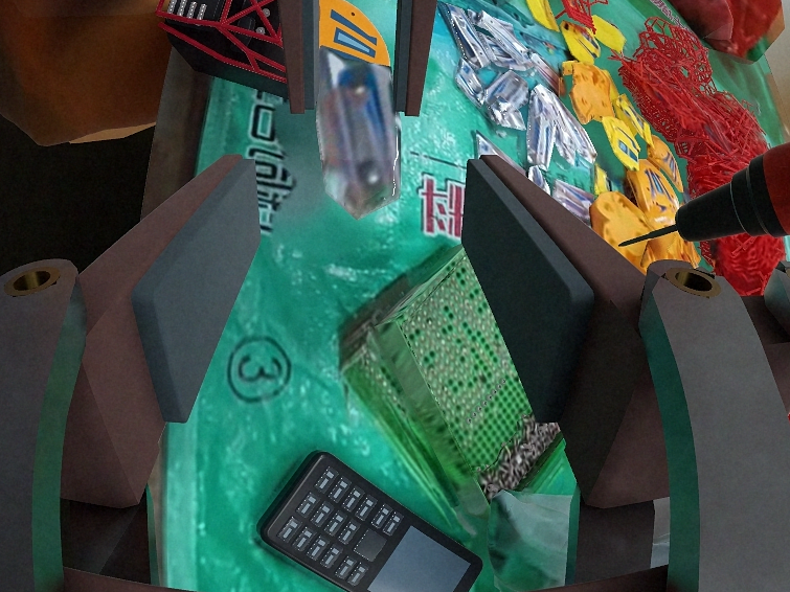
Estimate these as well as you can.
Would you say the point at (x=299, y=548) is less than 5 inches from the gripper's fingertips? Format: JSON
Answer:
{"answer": false}
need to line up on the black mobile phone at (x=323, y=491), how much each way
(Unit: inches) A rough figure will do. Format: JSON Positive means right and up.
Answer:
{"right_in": -1, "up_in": -6}
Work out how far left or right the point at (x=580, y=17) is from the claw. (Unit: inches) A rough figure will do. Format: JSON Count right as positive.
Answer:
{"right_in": 8}
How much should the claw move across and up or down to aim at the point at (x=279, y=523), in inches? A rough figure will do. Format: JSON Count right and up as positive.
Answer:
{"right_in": -1, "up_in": -6}
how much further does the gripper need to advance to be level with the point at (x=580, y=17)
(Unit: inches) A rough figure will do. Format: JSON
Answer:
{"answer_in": 14}
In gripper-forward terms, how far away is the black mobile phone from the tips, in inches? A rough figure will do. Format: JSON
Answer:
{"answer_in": 2}
